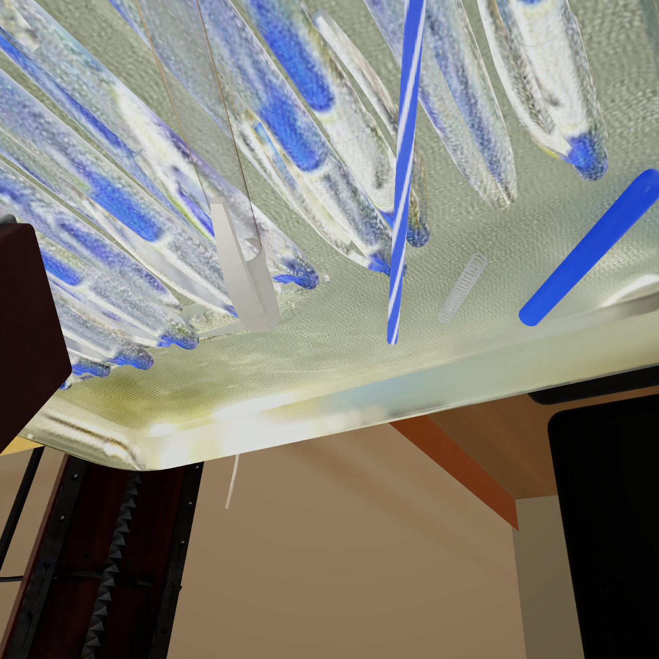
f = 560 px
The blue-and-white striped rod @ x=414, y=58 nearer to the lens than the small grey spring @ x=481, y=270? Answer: yes
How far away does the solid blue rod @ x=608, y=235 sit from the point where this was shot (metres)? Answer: 0.130 metres
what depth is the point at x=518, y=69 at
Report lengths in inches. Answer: 3.6 inches
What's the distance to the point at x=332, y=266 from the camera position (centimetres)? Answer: 15.6 centimetres
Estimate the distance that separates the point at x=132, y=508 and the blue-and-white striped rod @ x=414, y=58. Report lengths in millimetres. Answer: 572 millimetres
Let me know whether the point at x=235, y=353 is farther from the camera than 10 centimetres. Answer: yes
